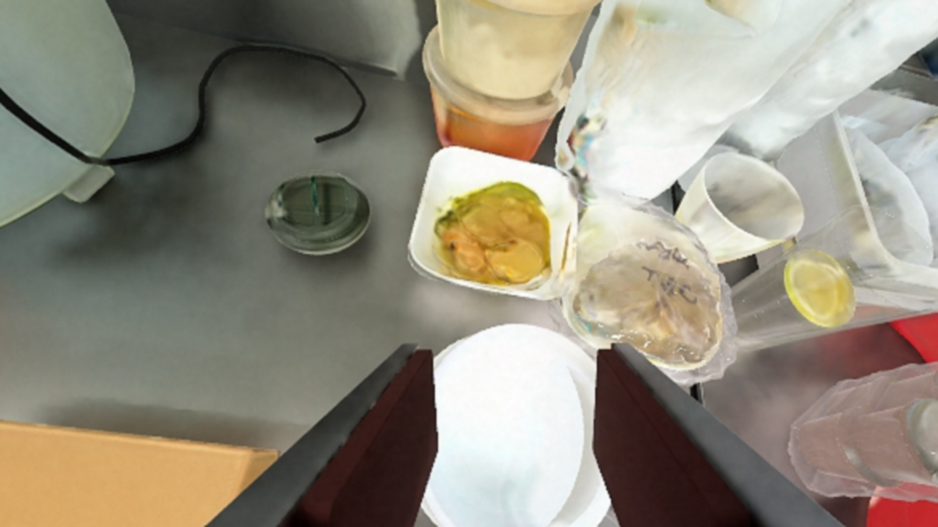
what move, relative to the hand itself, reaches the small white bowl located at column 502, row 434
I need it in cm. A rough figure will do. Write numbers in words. One centimetre to the left, eight centimetres down, eleven centimetres forward
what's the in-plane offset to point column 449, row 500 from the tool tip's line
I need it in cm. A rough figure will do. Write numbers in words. Three centimetres to the left, nine centimetres down
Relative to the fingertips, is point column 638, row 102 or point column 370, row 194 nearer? Point column 638, row 102
